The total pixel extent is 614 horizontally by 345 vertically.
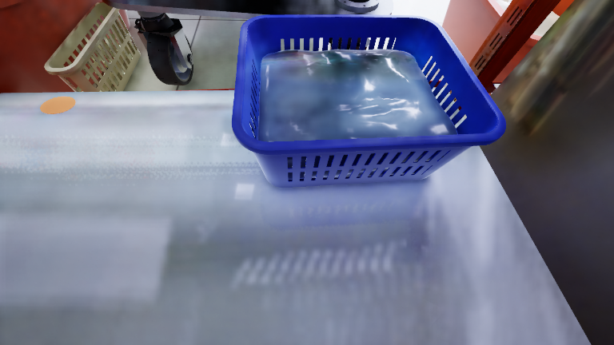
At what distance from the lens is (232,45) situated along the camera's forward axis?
0.751 metres

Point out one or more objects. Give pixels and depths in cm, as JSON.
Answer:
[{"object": "narrow cream basket", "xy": [121, 70], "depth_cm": 65.8}, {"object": "blue basket", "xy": [484, 128], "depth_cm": 28.3}]

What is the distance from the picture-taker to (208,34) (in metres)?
0.775

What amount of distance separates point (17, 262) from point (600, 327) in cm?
74.9

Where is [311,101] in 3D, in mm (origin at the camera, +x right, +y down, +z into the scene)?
(6, -99, 331)

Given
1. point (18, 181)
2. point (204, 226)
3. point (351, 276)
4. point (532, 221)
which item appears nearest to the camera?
point (351, 276)

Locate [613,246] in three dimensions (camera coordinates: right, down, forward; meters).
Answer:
(0.396, 0.095, 0.306)

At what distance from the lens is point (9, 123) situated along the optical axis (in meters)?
0.388

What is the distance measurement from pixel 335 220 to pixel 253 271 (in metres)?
0.122

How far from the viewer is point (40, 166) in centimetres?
34.9

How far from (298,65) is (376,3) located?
8.76 inches

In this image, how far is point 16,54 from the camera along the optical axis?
1.567ft

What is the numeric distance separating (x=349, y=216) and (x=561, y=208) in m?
0.333

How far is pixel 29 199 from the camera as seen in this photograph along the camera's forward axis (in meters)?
0.322

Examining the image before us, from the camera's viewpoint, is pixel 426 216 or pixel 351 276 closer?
pixel 351 276

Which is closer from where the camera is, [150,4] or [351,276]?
[351,276]

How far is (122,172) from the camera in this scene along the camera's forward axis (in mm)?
349

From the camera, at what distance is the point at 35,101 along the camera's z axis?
1.362 feet
